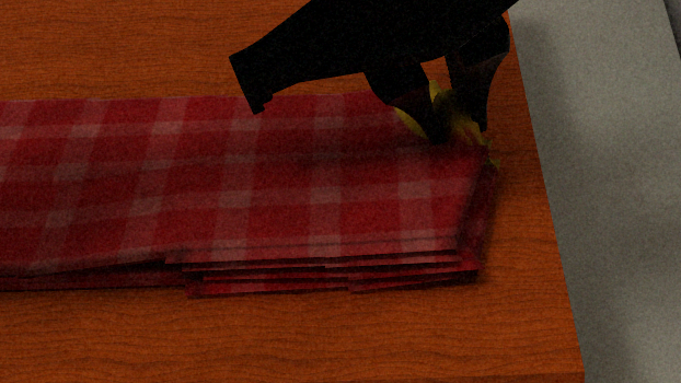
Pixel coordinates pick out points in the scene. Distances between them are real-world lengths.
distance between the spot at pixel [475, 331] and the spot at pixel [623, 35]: 48 cm
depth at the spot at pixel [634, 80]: 101 cm
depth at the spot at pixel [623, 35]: 107 cm
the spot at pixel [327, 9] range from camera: 69 cm
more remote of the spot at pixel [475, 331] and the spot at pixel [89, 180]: the spot at pixel [89, 180]
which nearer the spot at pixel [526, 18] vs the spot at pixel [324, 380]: the spot at pixel [324, 380]
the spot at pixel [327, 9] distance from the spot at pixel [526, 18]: 44 cm
